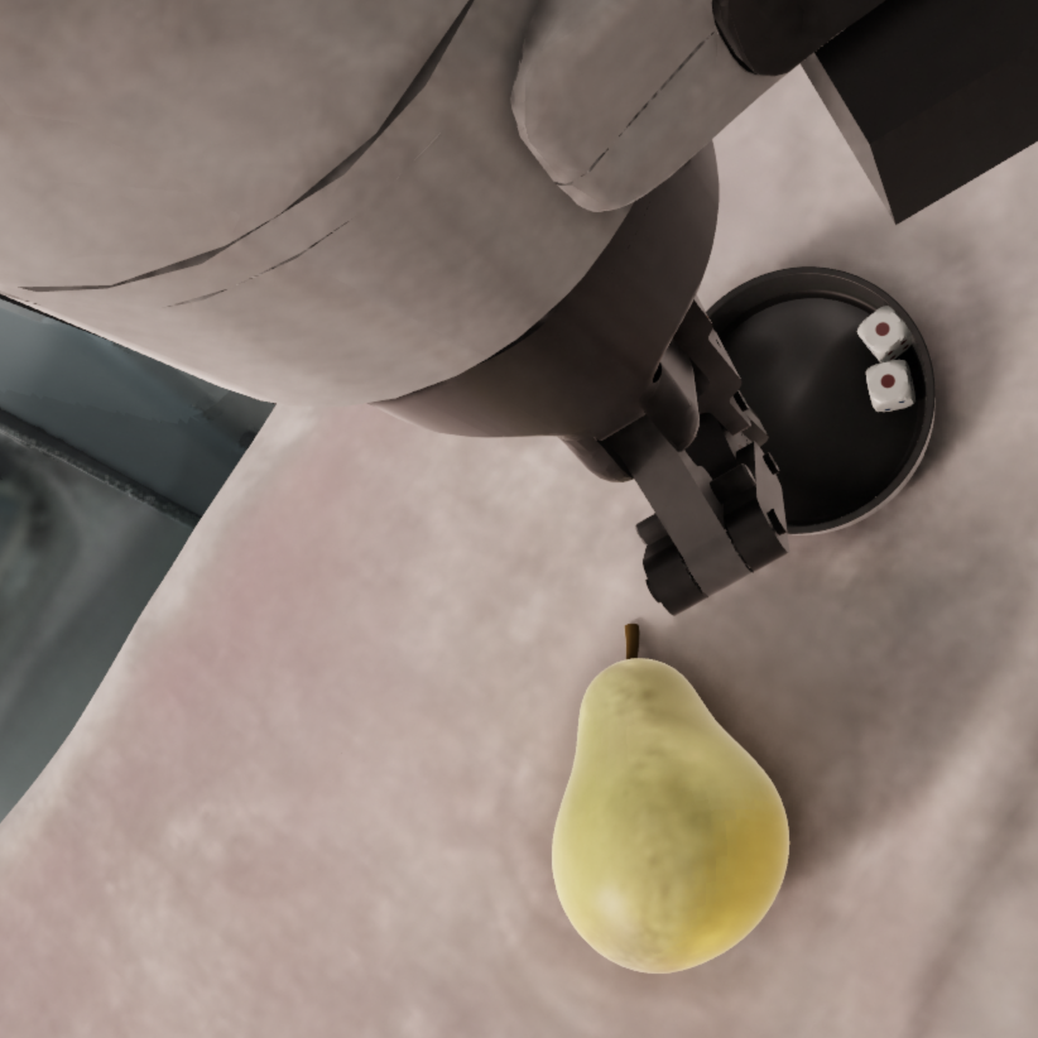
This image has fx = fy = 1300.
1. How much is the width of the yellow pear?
~6.4cm
